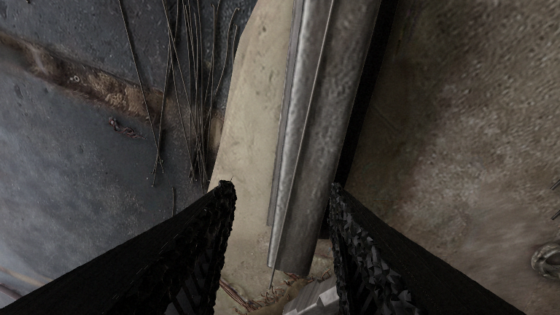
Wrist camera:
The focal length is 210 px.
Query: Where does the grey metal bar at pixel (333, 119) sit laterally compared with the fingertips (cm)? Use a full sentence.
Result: Laterally, the grey metal bar at pixel (333, 119) lies away from the gripper tips by 2.7 cm right.
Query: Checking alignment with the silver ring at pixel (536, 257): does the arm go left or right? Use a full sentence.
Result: In the photo, the silver ring at pixel (536, 257) is found to the right of the gripper.
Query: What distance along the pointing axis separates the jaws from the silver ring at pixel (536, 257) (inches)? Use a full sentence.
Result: To be level with the silver ring at pixel (536, 257), the gripper must still advance 1.4 in.
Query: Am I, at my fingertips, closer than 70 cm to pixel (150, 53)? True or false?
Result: True.
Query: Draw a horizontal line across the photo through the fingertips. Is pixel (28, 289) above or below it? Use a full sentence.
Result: In the photo, pixel (28, 289) is below the fingertips.
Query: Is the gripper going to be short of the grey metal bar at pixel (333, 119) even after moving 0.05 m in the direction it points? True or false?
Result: False.
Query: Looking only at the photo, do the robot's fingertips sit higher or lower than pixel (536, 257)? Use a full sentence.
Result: The robot's fingertips are higher in the photo.
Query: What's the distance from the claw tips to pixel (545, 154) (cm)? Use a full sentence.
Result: From the end effector fingertips to pixel (545, 154) it is 19.5 cm.
